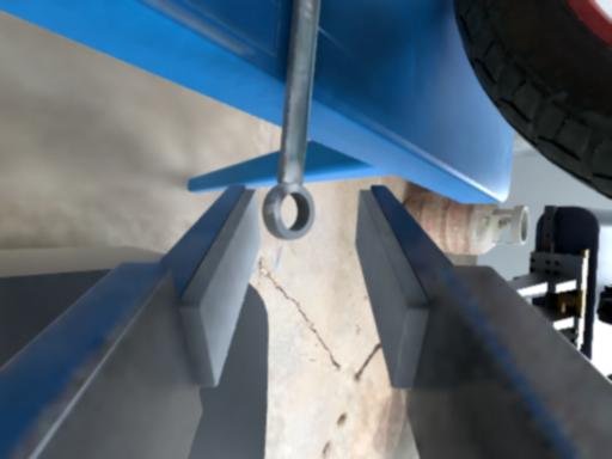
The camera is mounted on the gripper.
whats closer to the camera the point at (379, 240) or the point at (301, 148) Looks like the point at (379, 240).
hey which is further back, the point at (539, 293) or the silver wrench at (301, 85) The point at (539, 293) is farther.
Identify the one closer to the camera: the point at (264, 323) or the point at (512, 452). The point at (512, 452), by the look of it.
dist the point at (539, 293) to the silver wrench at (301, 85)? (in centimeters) Somewhere around 23.4 cm.
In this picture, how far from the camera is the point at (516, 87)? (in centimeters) Approximately 17.9 cm.
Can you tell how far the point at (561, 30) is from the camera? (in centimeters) Around 16.7 cm.
